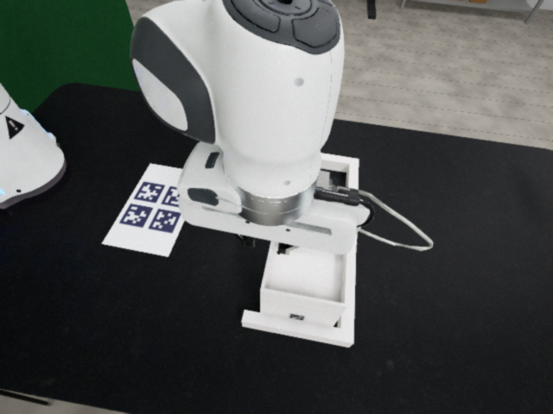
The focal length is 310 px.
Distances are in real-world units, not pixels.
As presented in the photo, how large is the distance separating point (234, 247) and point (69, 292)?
0.28 meters

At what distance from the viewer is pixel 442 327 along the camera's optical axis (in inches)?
19.44

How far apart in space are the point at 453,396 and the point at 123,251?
0.57 metres

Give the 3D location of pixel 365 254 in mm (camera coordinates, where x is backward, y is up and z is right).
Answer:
(-566, -87, 165)

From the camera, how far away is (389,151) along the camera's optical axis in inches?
28.87

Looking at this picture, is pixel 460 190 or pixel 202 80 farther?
pixel 460 190

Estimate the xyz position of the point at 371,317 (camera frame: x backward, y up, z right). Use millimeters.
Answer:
(-498, -180, 155)

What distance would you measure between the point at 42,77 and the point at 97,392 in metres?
1.25

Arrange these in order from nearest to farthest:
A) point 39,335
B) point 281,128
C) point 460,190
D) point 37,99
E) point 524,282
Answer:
point 281,128 < point 39,335 < point 524,282 < point 460,190 < point 37,99

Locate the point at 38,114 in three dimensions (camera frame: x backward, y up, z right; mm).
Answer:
(-755, 229, -587)

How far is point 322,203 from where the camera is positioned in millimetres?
308

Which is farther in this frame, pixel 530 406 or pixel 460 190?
pixel 460 190

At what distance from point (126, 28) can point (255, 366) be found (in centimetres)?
178.0

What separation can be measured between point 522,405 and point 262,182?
0.51 metres

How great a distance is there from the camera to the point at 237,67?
17.3cm

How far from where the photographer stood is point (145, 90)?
9.94 inches

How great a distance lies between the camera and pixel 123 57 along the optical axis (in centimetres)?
162.0

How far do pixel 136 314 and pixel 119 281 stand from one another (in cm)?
6.9

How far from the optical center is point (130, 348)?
45.5cm

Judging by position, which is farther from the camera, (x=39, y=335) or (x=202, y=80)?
(x=39, y=335)

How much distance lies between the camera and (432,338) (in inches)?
19.01

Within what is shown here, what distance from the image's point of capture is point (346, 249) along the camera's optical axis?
0.34 meters

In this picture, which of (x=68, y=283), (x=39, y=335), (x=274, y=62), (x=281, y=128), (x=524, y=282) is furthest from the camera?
(x=524, y=282)
